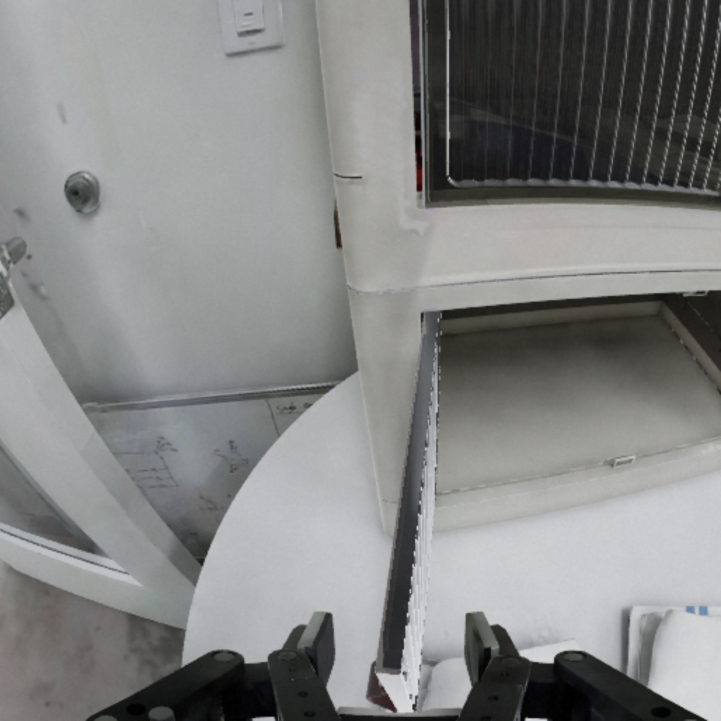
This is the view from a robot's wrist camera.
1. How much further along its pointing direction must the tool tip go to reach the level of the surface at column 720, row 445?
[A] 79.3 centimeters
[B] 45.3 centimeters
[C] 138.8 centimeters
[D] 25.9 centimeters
[D] 25.9 centimeters
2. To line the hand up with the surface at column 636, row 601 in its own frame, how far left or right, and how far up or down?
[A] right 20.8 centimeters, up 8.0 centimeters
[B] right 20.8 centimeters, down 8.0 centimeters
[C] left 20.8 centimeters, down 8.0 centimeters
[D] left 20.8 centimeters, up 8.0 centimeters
[B] right 20.8 centimeters, down 8.0 centimeters
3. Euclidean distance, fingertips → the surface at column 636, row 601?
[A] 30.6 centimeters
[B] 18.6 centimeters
[A] 30.6 centimeters
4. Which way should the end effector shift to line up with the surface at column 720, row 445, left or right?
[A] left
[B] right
[B] right
